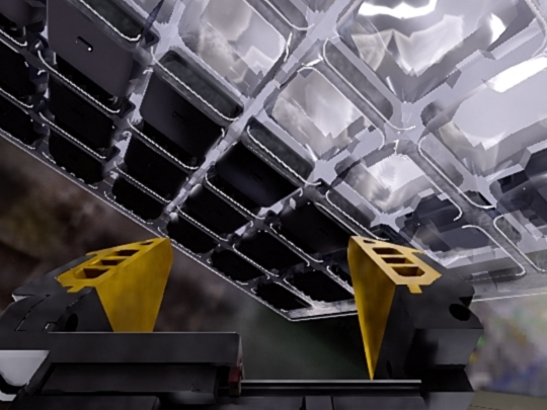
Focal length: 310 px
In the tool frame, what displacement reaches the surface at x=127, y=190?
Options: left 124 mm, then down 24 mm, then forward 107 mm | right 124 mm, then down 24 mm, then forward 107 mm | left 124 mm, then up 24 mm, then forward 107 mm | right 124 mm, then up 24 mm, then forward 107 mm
left 124 mm, then down 24 mm, then forward 107 mm
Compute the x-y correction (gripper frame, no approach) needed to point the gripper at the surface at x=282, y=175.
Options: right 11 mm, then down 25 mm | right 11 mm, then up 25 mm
right 11 mm, then up 25 mm
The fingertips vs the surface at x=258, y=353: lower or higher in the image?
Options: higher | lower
higher
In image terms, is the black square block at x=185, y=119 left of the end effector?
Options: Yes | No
Yes
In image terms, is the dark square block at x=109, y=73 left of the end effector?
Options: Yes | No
Yes
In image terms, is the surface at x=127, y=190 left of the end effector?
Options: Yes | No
Yes
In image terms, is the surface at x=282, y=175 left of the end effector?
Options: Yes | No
No
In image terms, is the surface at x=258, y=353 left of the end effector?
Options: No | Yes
Yes
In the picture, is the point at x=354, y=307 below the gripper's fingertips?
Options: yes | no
yes
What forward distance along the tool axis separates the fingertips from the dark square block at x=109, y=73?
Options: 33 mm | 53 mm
53 mm
